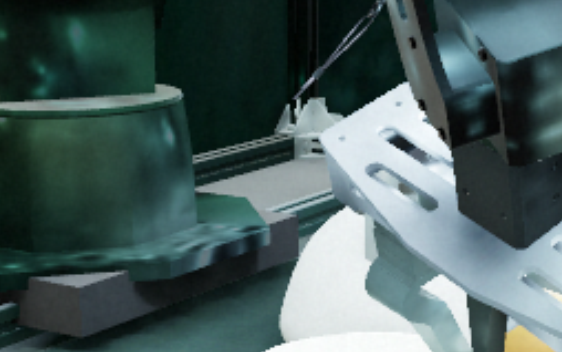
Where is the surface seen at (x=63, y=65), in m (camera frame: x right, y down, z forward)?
(-0.120, -0.061, 0.788)

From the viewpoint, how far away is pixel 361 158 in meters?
0.459

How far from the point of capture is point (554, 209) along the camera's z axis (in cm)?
41.3

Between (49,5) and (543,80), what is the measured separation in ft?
1.546

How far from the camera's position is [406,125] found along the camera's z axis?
1.538 feet

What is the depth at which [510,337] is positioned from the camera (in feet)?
1.881

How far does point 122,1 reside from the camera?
2.603ft

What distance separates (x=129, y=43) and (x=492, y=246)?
420 mm

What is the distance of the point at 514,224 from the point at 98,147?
38.3cm

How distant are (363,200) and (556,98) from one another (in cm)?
11.9

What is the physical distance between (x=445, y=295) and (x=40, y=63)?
272 mm

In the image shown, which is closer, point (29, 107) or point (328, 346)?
point (328, 346)

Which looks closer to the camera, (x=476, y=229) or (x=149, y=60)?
(x=476, y=229)

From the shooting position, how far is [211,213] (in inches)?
33.00

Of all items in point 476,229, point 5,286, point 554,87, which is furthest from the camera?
point 5,286

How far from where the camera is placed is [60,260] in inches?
29.11

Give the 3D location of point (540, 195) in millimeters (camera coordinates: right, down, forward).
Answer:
(74, 6, 406)

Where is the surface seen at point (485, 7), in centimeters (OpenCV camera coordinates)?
(5.3, -4.3, 36.7)

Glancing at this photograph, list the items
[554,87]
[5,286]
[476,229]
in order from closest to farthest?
[554,87] < [476,229] < [5,286]

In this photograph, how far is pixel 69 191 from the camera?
2.472 feet

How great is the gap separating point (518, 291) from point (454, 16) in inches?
3.28

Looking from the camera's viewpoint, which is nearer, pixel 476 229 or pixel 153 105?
pixel 476 229

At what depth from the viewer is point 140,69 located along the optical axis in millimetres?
803
